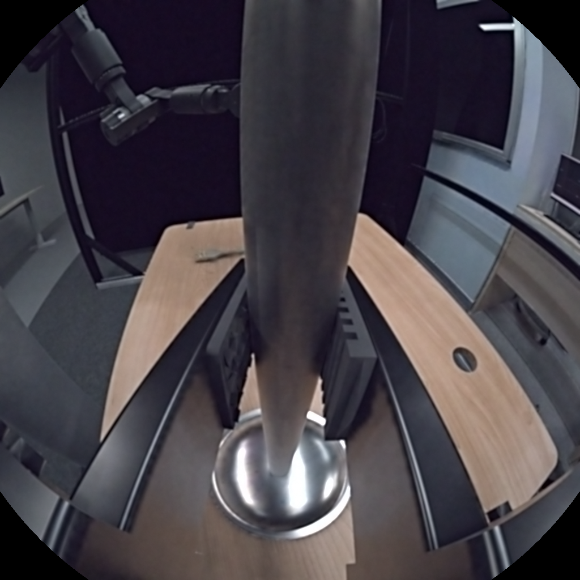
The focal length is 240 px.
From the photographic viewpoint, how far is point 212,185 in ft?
4.823

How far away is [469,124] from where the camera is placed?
0.944 m

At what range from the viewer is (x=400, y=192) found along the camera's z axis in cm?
138.0

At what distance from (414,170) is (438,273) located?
0.750 m

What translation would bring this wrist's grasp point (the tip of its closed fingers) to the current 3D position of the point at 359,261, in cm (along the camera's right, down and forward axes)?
(14.6, -6.3, 42.4)

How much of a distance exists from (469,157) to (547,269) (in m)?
0.807

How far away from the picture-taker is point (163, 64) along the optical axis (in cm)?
82.5

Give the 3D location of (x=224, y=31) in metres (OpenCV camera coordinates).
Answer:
(-0.357, -1.411, 0.748)

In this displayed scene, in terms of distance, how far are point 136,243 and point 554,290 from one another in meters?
2.633

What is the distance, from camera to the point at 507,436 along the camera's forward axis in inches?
7.46

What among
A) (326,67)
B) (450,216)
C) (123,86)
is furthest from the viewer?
(450,216)

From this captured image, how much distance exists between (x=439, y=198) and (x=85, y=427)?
6.670ft

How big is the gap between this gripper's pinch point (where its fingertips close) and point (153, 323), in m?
0.344

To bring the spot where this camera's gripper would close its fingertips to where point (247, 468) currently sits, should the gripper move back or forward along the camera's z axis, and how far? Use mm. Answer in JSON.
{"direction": "forward", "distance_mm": 109}

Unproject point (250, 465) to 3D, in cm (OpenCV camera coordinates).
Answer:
(-3.7, 16.3, 18.3)

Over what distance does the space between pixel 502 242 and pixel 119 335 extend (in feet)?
6.969

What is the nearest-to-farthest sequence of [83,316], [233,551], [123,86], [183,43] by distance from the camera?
[233,551]
[123,86]
[183,43]
[83,316]

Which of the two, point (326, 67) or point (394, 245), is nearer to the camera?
point (326, 67)

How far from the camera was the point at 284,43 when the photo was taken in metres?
0.016

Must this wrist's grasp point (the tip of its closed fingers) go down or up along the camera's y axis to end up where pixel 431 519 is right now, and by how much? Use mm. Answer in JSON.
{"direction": "down", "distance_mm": 17}

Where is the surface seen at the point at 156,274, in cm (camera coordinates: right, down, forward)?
(-26.7, -3.1, 43.6)

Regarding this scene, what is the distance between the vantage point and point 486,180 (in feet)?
3.210

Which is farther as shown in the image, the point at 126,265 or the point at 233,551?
the point at 126,265

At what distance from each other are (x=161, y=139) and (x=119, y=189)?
47.2cm

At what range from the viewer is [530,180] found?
0.732 meters

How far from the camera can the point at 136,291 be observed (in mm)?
1316

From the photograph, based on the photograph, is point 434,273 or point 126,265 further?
point 434,273
